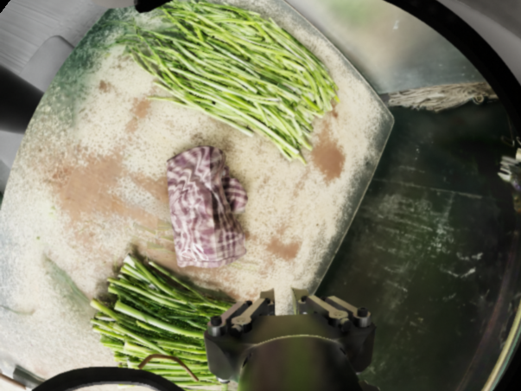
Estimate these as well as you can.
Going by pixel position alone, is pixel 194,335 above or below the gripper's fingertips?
below
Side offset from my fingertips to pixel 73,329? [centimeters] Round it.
37 centimeters to the left
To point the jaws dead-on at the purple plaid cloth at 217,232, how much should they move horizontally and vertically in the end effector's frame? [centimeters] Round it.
9 centimeters to the left; 5 centimeters up
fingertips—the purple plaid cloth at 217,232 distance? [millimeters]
~150 millimeters
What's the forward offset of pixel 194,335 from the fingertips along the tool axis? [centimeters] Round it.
~11 centimeters
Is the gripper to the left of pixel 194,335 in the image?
no
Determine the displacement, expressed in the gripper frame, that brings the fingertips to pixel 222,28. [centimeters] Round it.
9 centimeters to the left; 37 centimeters up; 5 centimeters forward
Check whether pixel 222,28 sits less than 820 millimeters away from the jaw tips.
yes
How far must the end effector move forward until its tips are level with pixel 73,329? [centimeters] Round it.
~6 centimeters
